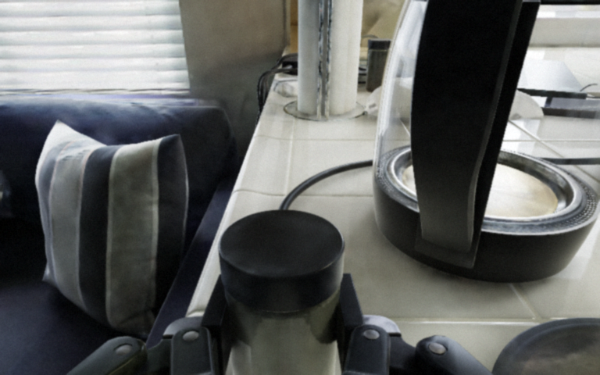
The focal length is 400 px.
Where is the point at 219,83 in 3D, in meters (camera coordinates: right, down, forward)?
(-0.272, -0.348, 1.341)

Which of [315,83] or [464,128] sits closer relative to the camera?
[464,128]

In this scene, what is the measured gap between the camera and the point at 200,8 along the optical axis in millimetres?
1239

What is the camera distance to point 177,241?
838 mm

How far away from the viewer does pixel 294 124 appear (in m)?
0.56

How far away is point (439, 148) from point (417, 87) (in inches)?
1.15

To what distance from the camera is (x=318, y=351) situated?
144 mm

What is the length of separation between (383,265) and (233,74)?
1166mm

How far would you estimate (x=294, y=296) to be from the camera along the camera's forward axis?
0.416 feet

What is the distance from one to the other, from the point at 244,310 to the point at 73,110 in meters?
1.15

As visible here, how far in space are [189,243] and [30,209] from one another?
0.46 metres

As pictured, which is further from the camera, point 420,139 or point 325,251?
point 420,139

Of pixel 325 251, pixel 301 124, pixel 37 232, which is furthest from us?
pixel 37 232

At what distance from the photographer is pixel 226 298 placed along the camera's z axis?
0.14m

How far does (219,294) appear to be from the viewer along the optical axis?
14.9cm

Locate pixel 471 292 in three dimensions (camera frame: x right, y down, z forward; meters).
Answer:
(0.109, 0.067, 0.254)

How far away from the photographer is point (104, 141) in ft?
3.52
